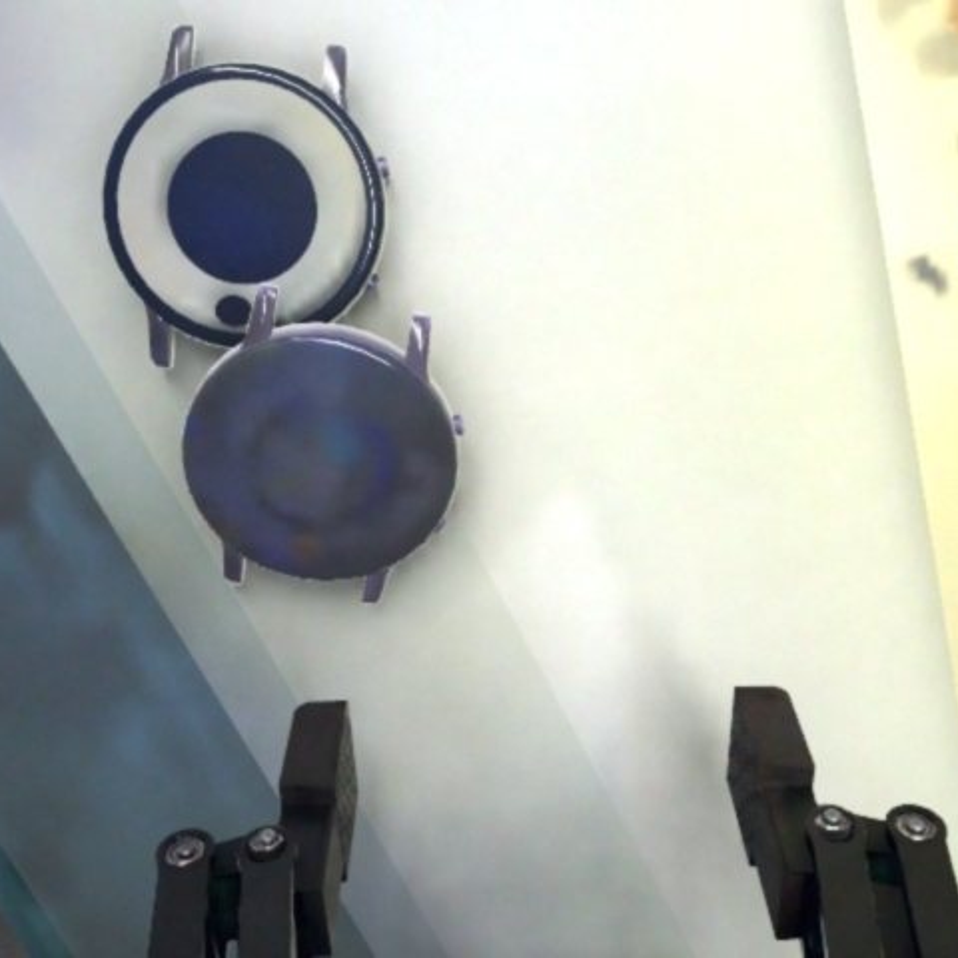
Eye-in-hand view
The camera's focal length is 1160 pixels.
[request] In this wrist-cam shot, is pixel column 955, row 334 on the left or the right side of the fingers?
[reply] Right
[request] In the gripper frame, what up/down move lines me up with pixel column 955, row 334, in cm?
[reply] Up 4.2cm
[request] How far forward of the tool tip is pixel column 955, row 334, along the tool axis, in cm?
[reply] 6.4cm
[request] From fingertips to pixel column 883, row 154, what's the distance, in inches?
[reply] 4.7in
